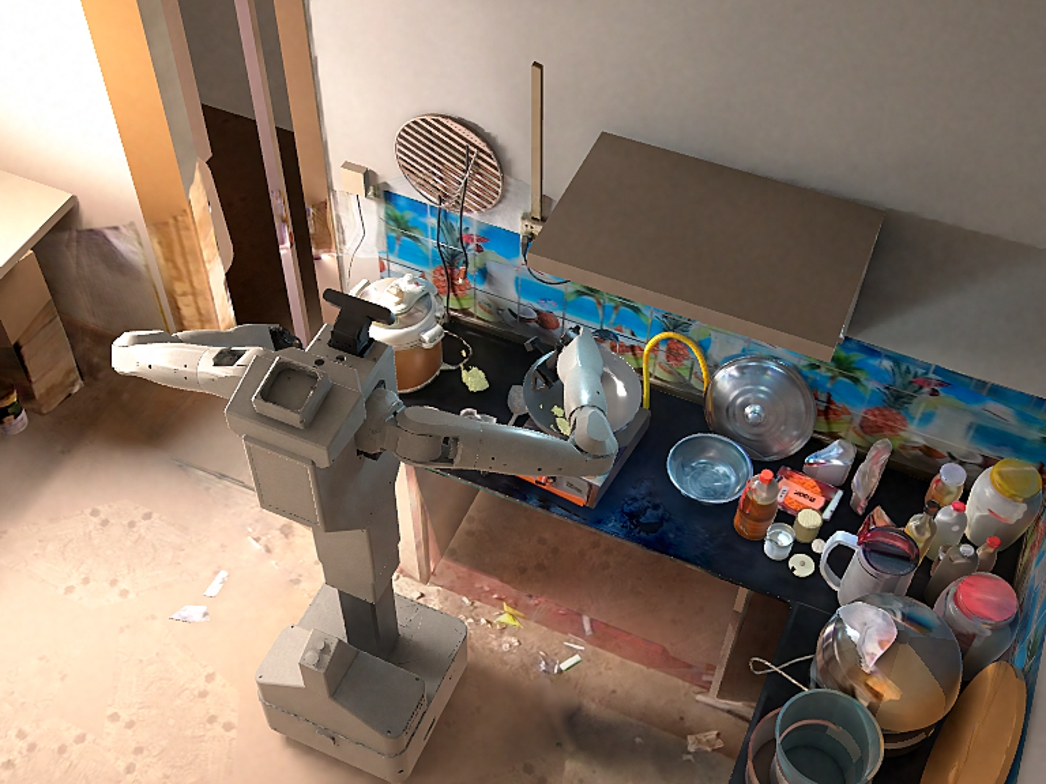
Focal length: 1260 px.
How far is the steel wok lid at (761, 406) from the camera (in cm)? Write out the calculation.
Real size ≈ 33.3 cm
Edges: (713, 373), (808, 439)
Apparent size = √((808 − 713)² + (439 − 373)²) = 116 px
Distance from the camera = focal length × real size / apparent size = 1260 × 33.3 / 116 = 361.7 cm
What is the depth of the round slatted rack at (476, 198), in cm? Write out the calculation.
Real size ≈ 33.7 cm
Edges: (407, 121), (491, 205)
Apparent size = √((491 − 407)² + (205 − 121)²) = 119 px
Distance from the camera = focal length × real size / apparent size = 1260 × 33.7 / 119 = 356.8 cm
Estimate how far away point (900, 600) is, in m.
3.13
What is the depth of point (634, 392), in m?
3.62
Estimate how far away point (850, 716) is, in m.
3.03
